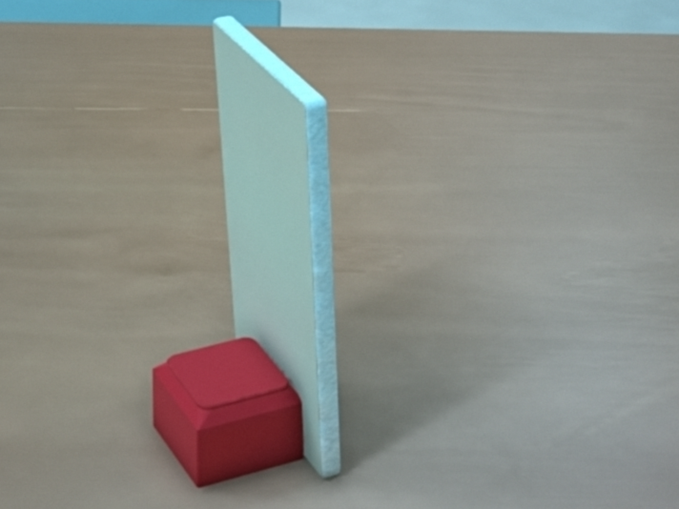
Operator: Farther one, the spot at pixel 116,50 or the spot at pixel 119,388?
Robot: spot at pixel 116,50
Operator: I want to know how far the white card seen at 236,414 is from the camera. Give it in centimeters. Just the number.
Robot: 57.3
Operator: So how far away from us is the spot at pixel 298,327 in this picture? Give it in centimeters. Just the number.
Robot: 56.8
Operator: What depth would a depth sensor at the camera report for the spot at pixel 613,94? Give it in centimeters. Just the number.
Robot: 77.9
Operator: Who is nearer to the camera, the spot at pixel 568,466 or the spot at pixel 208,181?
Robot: spot at pixel 568,466
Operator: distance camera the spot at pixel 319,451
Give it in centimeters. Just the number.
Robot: 57.8
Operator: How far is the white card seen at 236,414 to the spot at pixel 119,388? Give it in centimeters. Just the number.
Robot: 5.6
